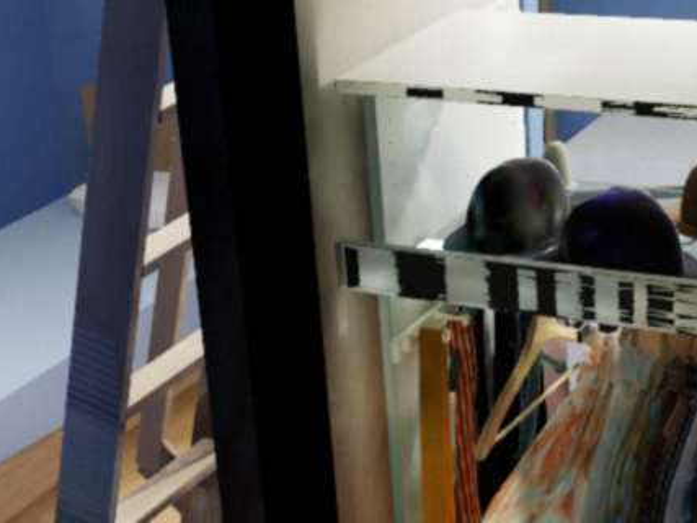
**Question:** Depth to the empty wooden hanger at (490, 429), please.
**Answer:** Approx. 9.0 feet.

**Question:** Please report the distance between the lens and the mustard yellow necktie at (430, 396).
**Answer:** Approx. 9.0 feet.

**Question:** Measure the straight-line distance from the dark blue shirt at (691, 502) to the mustard yellow necktie at (430, 396).
**Answer:** Approx. 1.4 feet.

**Question:** Tell me the distance from the camera to the orange patterned shirt at (557, 460).
**Answer:** Approx. 8.7 feet.

**Question:** Is the camera more than 5.7 feet away from the dark blue shirt at (691, 502)?
**Answer:** Yes.

**Question:** Quick one: depth of the spot at pixel (343, 214)?
**Answer:** Approx. 8.7 feet.

**Question:** What's the range from the camera to the spot at pixel (265, 115)?
**Answer:** Approx. 8.4 feet.

**Question:** Tell me the distance from the camera to the spot at pixel (475, 100).
**Answer:** Approx. 8.1 feet.

